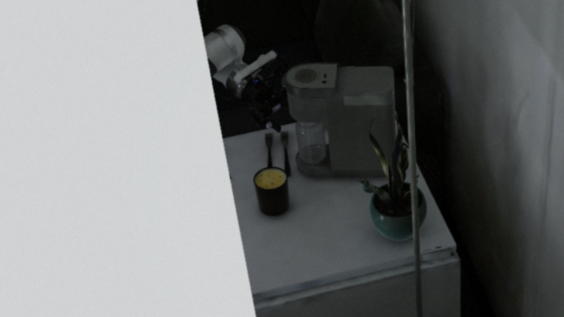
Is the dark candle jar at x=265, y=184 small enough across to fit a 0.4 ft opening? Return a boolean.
True
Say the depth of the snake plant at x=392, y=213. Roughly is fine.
About 8 ft
